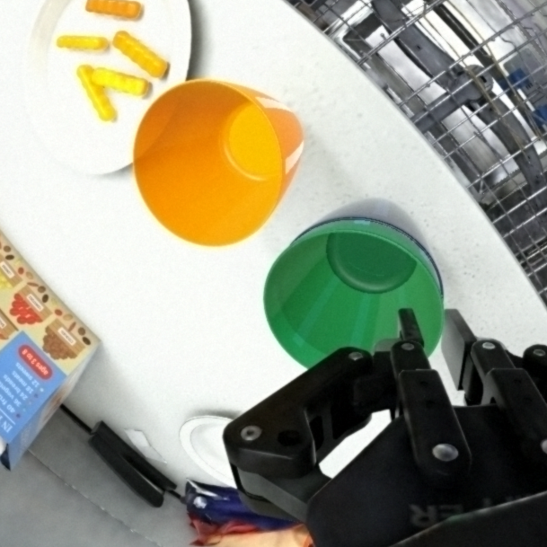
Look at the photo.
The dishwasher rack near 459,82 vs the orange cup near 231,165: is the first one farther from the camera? yes
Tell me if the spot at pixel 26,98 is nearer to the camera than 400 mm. yes
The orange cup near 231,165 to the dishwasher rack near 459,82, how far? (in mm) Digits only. 342
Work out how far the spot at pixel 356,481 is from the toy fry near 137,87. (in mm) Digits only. 255
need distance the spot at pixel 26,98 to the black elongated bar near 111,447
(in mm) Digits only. 474
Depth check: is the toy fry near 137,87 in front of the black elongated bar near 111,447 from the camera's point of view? yes
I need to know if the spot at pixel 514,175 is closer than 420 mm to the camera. no
